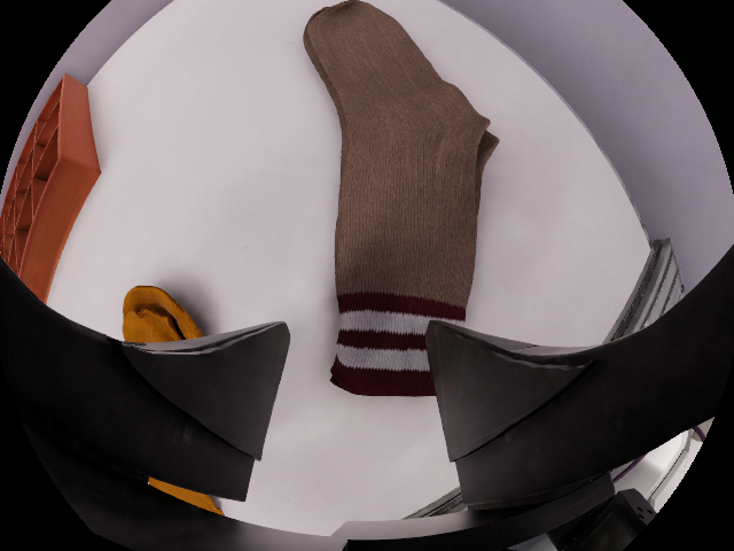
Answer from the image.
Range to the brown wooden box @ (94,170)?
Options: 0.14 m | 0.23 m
0.14 m

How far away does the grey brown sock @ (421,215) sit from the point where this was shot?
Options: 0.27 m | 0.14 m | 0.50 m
0.14 m

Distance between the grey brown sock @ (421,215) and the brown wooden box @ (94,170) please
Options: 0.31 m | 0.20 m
0.31 m

